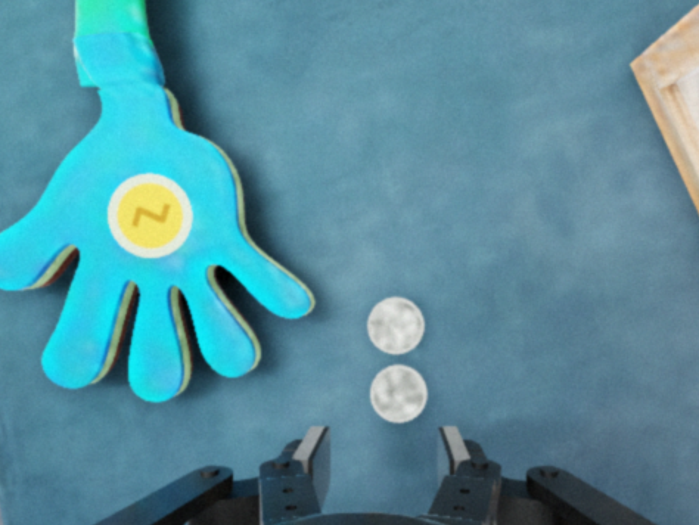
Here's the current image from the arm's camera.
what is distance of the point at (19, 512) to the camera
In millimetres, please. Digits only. 251
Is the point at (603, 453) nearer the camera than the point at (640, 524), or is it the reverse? point at (640, 524)
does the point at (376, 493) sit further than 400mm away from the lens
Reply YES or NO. NO
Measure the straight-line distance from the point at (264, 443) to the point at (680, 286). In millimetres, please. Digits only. 196
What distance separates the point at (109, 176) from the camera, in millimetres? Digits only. 227
